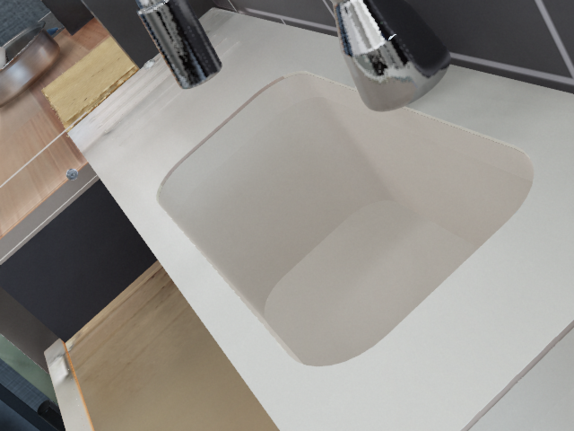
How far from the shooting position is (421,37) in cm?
24.3

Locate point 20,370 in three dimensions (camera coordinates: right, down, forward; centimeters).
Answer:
(-16.7, 9.7, 49.6)

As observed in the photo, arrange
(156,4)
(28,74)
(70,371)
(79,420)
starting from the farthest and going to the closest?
(28,74) > (70,371) > (79,420) > (156,4)

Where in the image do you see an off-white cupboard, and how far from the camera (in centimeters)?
(64, 387), 45.4 centimeters

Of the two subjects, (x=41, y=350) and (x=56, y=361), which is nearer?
(x=56, y=361)

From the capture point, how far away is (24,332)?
0.530 m

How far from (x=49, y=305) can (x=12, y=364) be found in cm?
4.7

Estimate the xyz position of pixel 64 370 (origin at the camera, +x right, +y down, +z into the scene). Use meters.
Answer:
(-0.131, 0.091, 0.468)

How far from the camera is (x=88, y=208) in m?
0.474

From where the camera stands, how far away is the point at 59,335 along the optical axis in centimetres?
49.1

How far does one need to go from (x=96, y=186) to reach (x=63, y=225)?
0.031 metres

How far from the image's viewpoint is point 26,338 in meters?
0.522

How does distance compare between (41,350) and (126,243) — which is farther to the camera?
(41,350)

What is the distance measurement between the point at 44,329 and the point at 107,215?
147 millimetres

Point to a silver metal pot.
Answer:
(40,46)

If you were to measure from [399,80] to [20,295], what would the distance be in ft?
1.029

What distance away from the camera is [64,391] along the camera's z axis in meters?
0.450

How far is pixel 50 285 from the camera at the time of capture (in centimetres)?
47.9

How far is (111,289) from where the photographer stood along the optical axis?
1.626 ft
